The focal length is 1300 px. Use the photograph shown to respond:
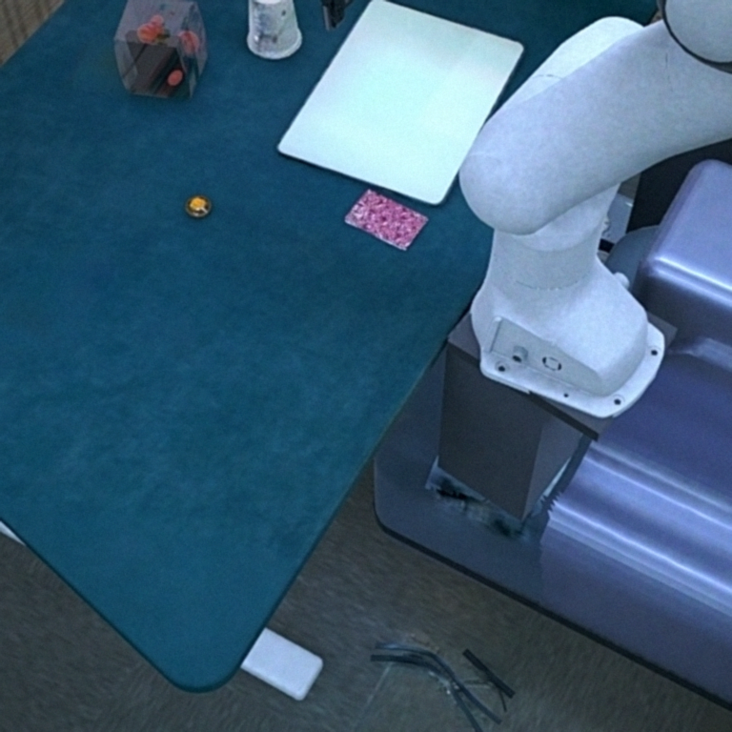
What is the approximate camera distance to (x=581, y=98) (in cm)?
110.7

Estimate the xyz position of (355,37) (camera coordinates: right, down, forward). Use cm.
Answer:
(-1.4, -44.3, 175.3)

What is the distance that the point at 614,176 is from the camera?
114.1cm

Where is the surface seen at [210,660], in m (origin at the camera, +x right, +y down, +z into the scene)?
(-0.157, 0.298, 1.312)

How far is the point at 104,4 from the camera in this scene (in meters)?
1.800

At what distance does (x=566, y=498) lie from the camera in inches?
69.73

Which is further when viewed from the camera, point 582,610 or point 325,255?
point 582,610

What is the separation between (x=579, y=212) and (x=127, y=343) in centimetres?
55.2

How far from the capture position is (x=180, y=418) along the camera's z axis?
145.8 cm

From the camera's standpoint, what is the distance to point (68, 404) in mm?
1469

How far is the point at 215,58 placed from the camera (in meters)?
1.744

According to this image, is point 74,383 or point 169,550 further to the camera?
point 74,383

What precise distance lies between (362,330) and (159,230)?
29.0cm

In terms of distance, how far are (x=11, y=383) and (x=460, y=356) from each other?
0.514 metres

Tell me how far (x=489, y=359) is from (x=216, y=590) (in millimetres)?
398

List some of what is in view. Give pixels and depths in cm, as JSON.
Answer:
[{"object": "translucent box", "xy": [148, 64], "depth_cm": 165.6}, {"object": "whiteboard", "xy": [453, 73], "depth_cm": 171.7}, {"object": "playing card", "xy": [375, 217], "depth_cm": 159.7}]

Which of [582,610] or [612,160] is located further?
[582,610]

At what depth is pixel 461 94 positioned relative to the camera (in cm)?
169.8
